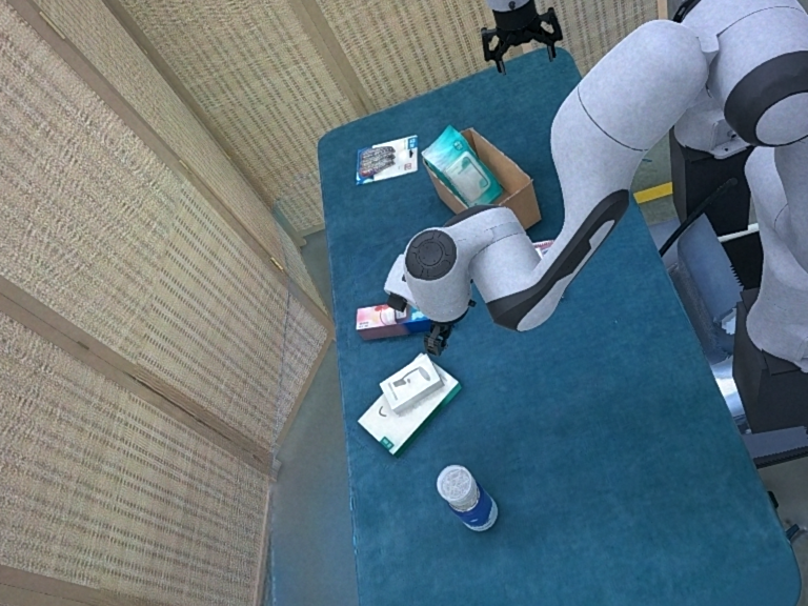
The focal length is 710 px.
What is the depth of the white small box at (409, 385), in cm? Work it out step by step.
True size ≈ 11.3 cm
Edges: (387, 399), (436, 369)
Size in pixels = √((436 - 387)² + (399 - 369)²) = 57 px
Depth = focal length · true size / size in pixels = 710 · 11.3 / 57 = 140.8 cm
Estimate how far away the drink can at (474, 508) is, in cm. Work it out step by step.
True size ≈ 6.5 cm
Edges: (460, 520), (490, 496)
Size in pixels = √((490 - 460)² + (520 - 496)²) = 38 px
Depth = focal length · true size / size in pixels = 710 · 6.5 / 38 = 121.4 cm
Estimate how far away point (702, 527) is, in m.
1.122
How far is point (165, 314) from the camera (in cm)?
179.1
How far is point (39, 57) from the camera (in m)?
1.395
